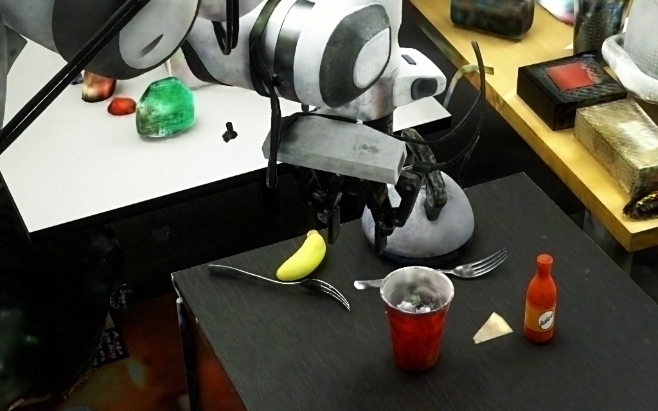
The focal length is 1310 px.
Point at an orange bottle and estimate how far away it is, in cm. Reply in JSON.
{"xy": [541, 327], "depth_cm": 147.5}
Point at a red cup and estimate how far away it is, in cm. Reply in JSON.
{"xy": [407, 329], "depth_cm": 141.2}
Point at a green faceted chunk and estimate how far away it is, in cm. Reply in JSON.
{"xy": [172, 100], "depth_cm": 196.5}
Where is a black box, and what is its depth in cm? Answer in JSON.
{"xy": [544, 85], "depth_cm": 181.3}
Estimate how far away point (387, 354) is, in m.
1.48
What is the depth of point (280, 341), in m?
1.50
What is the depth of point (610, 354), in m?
1.47
